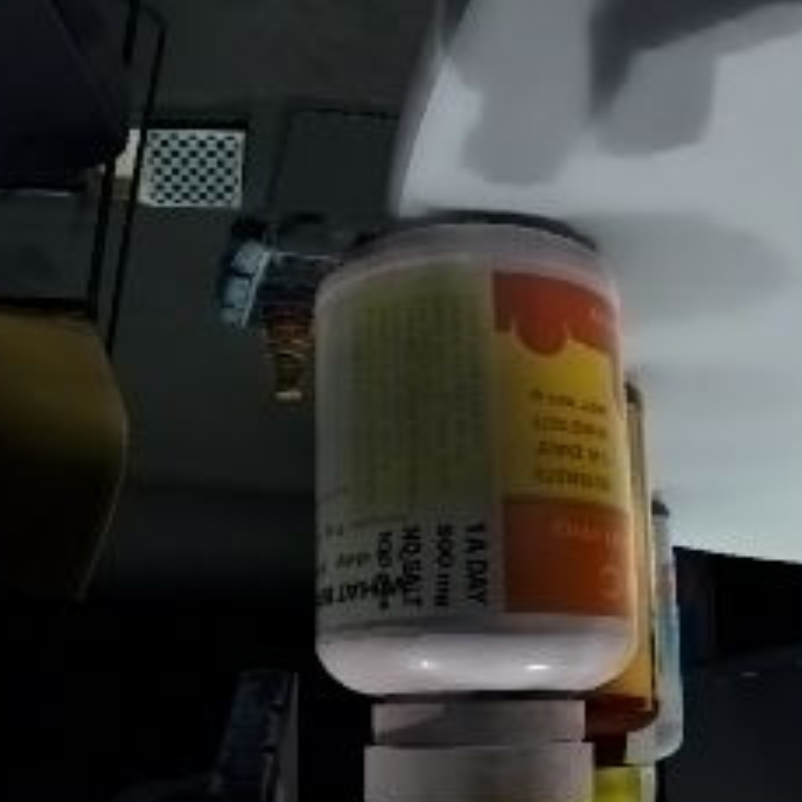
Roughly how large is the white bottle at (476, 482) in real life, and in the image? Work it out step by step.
Actual size ≈ 7.7 cm
Opposite edges: (476, 224), (476, 703)
Size in pixels = 703 - 224 = 479 px
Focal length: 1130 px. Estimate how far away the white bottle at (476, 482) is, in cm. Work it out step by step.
Distance from the camera = focal length · actual size / size in pixels = 1130 · 7.7 / 479 = 18.2 cm
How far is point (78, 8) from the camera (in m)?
0.303
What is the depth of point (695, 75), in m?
0.137
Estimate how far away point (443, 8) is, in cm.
13.2
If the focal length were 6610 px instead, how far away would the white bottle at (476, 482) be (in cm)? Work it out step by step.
Distance from the camera = focal length · actual size / size in pixels = 6610 · 7.7 / 479 = 106.3 cm
